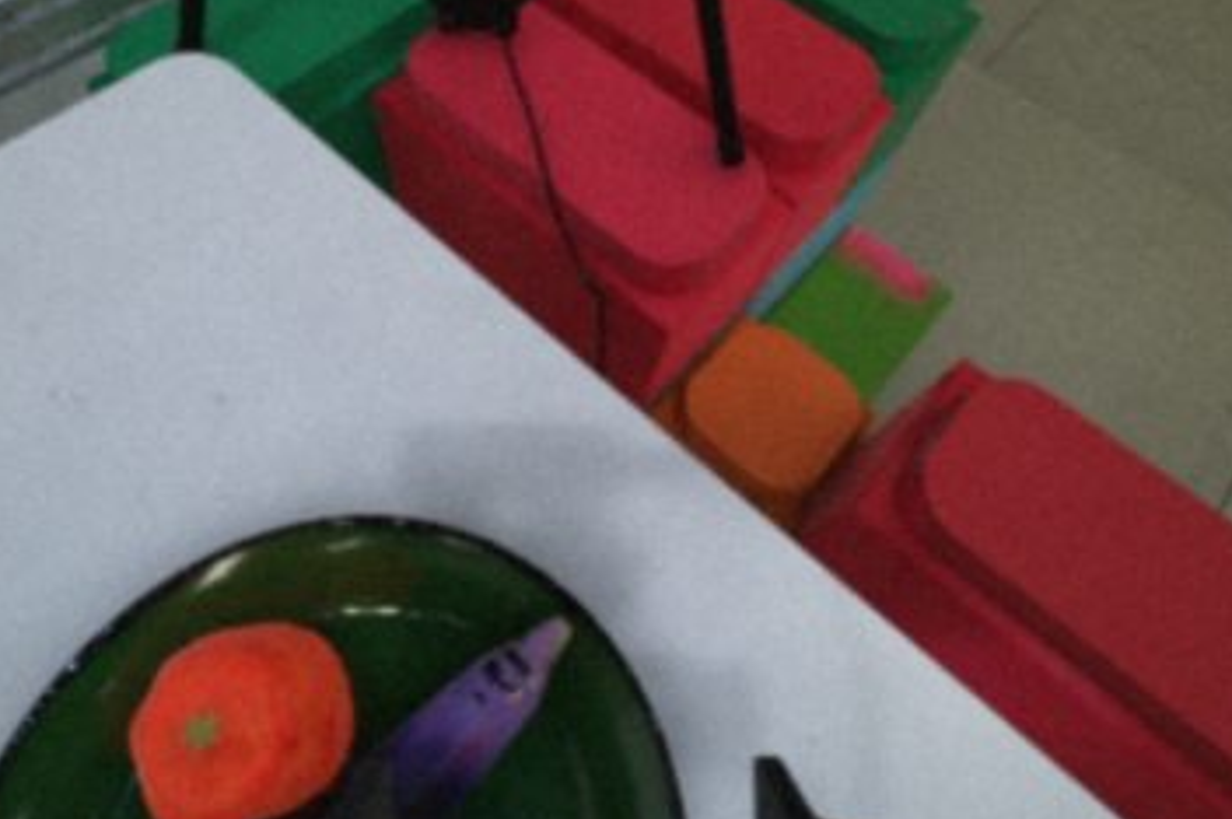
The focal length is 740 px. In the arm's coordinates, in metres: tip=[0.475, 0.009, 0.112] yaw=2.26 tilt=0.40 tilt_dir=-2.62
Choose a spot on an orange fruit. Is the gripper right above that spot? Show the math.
Orange fruit: pixel (257, 701)
Going straight down, the gripper lands at: (557, 759)
Offset right in the picture ≈ -0.093 m
Offset up in the picture ≈ 0.017 m
Picture right, in the arm's axes = (cos(yaw), sin(yaw)) = (cos(2.26), sin(2.26)) = (-0.636, 0.772)
Picture up, in the arm's axes = (-sin(yaw), cos(yaw)) = (-0.772, -0.636)
Move = offset right * picture right + offset up * picture up = -0.093 * (-0.636, 0.772) + 0.017 * (-0.772, -0.636) = (0.046, -0.083) m
Target = tip + move = (0.475, 0.009) + (0.046, -0.083) = (0.521, -0.074) m
Distance to move = sqrt(0.046^2 + (-0.083)^2) = 0.095 m
Lined up (within 0.02 m)? 0.095 >= 0.02, so no
